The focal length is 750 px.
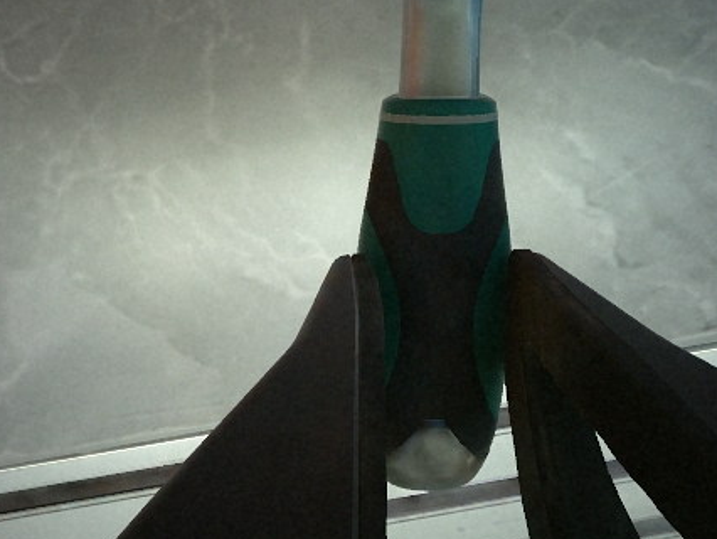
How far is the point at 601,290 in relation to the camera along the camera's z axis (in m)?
0.235

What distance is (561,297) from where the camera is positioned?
0.090m

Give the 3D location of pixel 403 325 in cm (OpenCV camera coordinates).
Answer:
(0.7, 0.8, 11.3)

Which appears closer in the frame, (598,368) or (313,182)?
(598,368)

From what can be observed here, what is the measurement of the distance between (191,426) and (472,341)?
0.147 meters

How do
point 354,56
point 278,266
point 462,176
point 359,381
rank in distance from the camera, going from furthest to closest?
point 278,266
point 354,56
point 462,176
point 359,381

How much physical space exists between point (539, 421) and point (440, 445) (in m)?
0.022

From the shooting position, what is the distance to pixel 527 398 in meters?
0.104

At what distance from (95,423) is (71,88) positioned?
104 millimetres

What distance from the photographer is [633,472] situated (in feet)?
0.237

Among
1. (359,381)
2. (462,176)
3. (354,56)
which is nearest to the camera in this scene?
(359,381)

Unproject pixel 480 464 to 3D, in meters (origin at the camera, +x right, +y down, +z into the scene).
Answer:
(0.020, 0.032, 0.125)

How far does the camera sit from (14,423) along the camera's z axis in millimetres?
229

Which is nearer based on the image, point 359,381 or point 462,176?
point 359,381

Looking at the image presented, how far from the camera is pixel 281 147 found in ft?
0.668

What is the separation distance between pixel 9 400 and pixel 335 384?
18.9 cm

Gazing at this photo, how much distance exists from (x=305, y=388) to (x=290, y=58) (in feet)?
0.467

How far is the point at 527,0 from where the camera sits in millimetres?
196

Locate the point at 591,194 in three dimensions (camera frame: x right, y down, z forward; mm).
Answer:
(68, -22, 221)

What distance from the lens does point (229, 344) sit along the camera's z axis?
0.743 feet

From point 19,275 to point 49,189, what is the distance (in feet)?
0.092

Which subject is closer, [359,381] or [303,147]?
[359,381]

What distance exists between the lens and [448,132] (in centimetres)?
10.4
